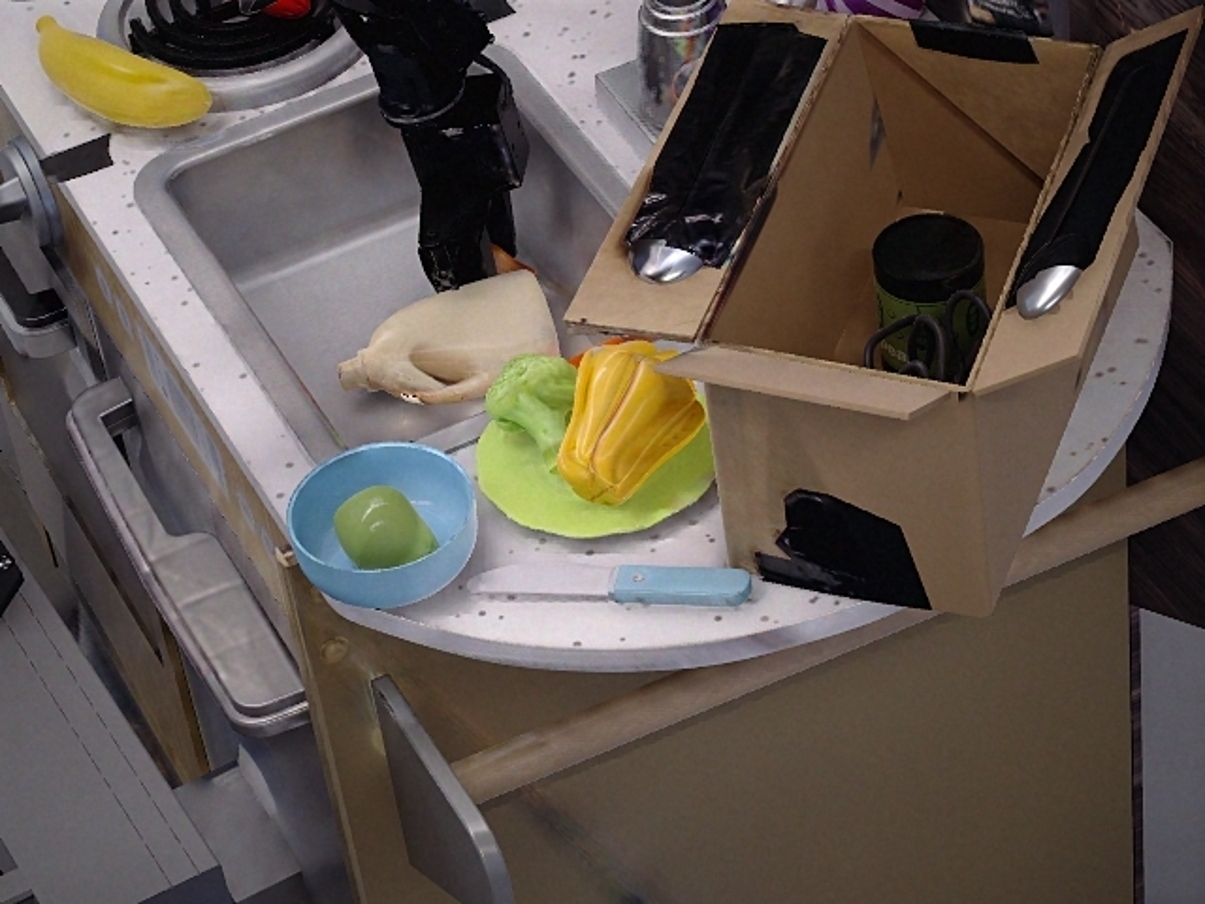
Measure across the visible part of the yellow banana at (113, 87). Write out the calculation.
Physical size ~ 3.2 cm
Edge pixels: (101, 116), (128, 52)
Size in the image = sqrt((128 - 101)**2 + (116 - 52)**2) = 69 px
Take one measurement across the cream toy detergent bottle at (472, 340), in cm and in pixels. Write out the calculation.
Physical size ~ 9.7 cm
Edge pixels: (341, 381), (551, 316)
Size in the image = sqrt((551 - 341)**2 + (381 - 316)**2) = 220 px
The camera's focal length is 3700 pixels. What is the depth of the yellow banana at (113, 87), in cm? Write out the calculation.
Distance from the camera = focal length * physical size / size in the image = 3700 * 3.2 / 69 = 171.6 cm
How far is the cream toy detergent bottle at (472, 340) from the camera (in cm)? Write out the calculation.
Distance from the camera = focal length * physical size / size in the image = 3700 * 9.7 / 220 = 163.1 cm
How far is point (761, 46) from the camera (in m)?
1.507
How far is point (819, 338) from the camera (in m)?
1.517
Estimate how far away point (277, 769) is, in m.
1.798
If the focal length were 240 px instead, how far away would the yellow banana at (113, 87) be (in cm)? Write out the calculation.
Distance from the camera = focal length * physical size / size in the image = 240 * 3.2 / 69 = 11.1 cm
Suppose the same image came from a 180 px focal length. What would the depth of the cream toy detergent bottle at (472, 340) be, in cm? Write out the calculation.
Distance from the camera = focal length * physical size / size in the image = 180 * 9.7 / 220 = 7.9 cm
